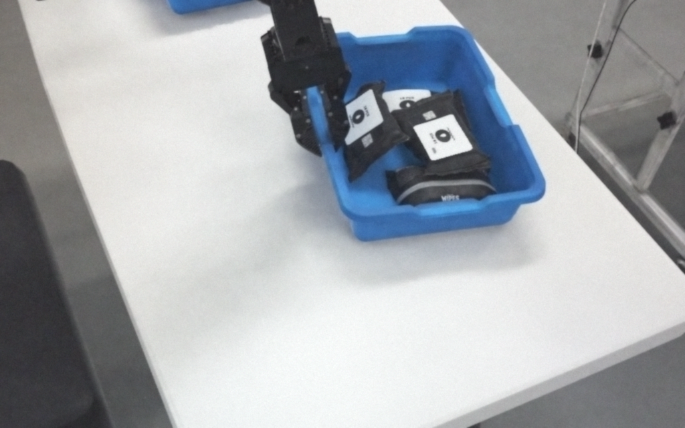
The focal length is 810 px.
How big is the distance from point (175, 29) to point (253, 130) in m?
0.243

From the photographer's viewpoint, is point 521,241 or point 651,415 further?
point 651,415

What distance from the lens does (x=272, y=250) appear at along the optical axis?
36.28 inches

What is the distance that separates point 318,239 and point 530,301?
0.250m

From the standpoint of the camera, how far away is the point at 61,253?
6.058 ft

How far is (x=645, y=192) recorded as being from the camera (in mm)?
1945

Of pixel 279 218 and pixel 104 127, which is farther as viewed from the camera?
pixel 104 127

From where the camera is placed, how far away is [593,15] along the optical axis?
102.60 inches

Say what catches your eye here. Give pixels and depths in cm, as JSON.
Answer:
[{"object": "black pouch", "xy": [438, 146], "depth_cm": 96.8}, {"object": "table", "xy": [657, 73], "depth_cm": 177.9}]

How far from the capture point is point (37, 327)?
1.226m

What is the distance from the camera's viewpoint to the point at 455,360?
842mm

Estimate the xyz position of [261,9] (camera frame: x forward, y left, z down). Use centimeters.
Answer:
(122.3, 12.2, -31.1)

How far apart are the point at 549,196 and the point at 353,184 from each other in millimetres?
246

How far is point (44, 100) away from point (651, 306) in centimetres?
176.3

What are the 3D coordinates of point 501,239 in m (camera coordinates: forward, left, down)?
(0.955, -0.188, 0.030)

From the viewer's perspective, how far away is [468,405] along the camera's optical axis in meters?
0.809

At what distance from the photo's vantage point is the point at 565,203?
3.282 ft

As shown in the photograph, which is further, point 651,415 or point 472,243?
point 651,415
